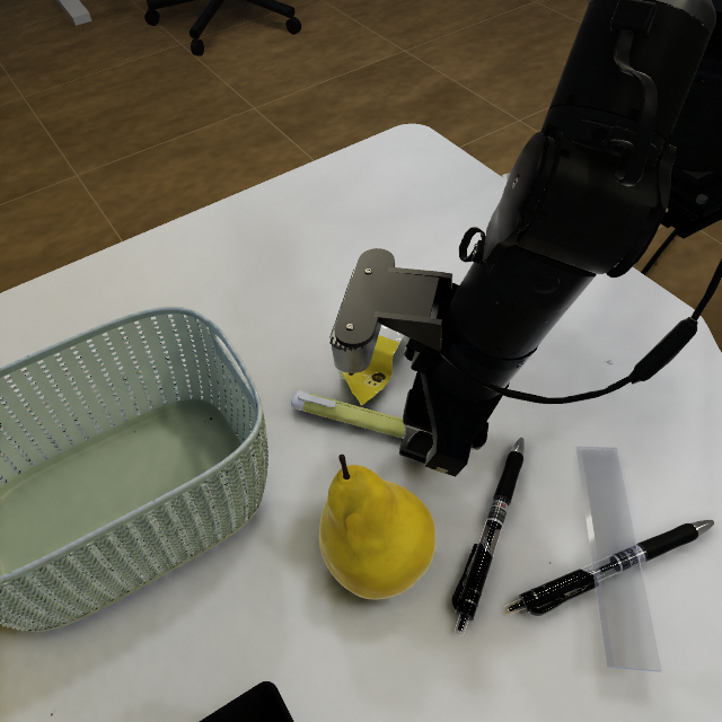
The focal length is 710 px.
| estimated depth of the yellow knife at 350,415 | 52.9 centimeters. |
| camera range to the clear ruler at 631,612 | 41.2 centimeters. |
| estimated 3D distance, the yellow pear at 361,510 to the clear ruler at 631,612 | 16.7 centimeters. |
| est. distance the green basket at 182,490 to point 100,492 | 14.2 centimeters. |
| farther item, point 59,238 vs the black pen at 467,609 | Point 59,238. |
